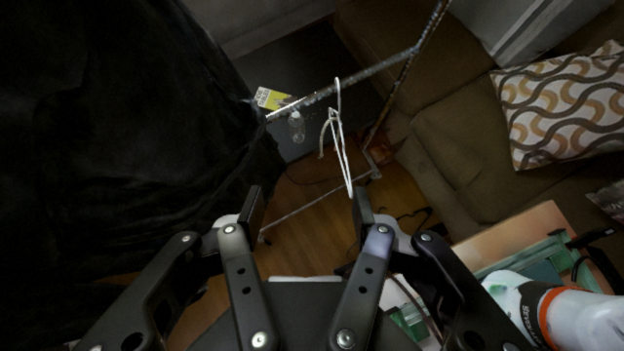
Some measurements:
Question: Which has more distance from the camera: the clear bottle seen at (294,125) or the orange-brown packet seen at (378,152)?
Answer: The orange-brown packet, I'd say.

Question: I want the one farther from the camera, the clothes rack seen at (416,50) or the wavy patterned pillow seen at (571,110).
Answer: Looks like the wavy patterned pillow.

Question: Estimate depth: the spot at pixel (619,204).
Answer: Roughly 87.1 cm.

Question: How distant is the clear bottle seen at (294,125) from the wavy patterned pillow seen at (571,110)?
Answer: Straight line: 99.7 cm.

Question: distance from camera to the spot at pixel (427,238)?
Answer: 11.4 cm or so.

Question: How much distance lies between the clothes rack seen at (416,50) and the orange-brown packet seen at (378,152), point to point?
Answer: roughly 85.1 cm

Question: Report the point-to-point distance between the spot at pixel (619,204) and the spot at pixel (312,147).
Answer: Approximately 109.9 cm.

